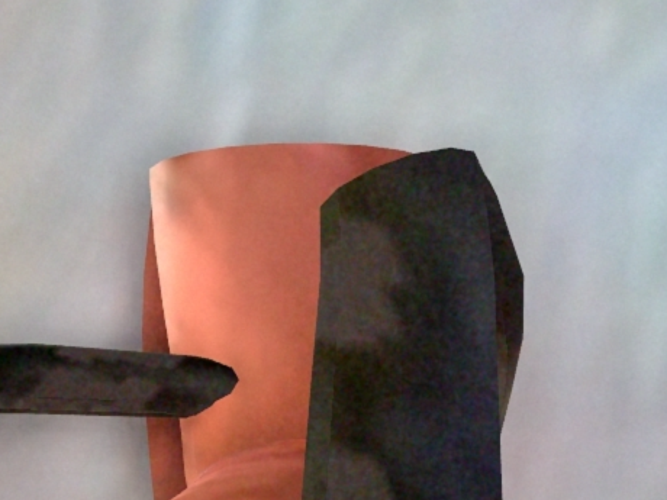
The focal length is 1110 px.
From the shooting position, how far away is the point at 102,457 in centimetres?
18.9

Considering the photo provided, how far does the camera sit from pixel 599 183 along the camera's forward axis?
215 millimetres

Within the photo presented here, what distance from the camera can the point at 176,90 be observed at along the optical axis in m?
0.232

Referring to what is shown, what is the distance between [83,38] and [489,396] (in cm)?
17.6

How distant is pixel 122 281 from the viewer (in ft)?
0.681

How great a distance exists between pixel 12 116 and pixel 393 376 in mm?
163

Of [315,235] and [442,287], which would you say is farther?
[315,235]

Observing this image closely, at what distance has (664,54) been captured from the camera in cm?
23.2

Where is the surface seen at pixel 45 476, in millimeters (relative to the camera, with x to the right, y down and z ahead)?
(-48, 38, 187)

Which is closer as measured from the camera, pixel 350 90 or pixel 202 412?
pixel 202 412

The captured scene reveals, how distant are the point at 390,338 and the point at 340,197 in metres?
0.015

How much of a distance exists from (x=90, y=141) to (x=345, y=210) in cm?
14.1

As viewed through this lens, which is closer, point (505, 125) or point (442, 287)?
point (442, 287)

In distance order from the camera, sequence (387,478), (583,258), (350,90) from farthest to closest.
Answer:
(350,90) → (583,258) → (387,478)

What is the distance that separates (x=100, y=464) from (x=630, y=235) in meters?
0.105

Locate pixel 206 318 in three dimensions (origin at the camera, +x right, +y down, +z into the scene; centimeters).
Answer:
(-2.0, 1.1, 17.6)

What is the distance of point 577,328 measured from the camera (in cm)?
19.7

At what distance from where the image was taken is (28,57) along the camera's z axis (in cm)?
23.9

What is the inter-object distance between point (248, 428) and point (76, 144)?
8.8 cm

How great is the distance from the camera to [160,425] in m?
0.183

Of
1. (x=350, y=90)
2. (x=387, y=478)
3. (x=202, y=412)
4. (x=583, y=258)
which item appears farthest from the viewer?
(x=350, y=90)

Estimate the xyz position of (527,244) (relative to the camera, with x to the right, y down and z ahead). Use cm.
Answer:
(3.6, -0.1, 20.8)

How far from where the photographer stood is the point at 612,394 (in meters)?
0.190
